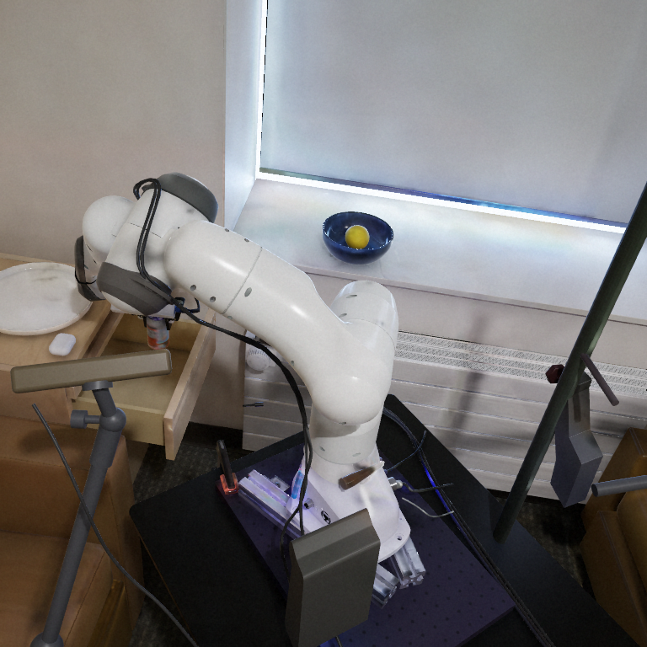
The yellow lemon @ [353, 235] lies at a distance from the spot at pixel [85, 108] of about 0.71 m.
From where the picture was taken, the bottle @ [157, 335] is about 1.65 m away.
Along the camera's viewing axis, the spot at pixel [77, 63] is 1.55 m out.
